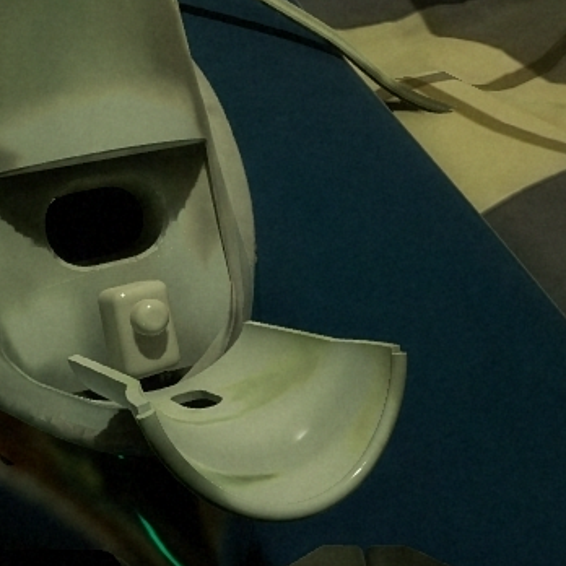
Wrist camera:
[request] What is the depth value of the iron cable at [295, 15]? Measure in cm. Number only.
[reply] 29.8
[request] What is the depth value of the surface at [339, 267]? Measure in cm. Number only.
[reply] 20.2
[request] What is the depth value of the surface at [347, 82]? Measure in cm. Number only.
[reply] 28.6
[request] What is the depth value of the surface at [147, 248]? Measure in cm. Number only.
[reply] 12.9
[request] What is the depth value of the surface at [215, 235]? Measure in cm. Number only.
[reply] 13.2
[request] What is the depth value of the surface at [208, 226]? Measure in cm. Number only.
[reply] 13.2
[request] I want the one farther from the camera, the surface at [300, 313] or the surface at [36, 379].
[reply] surface at [300, 313]
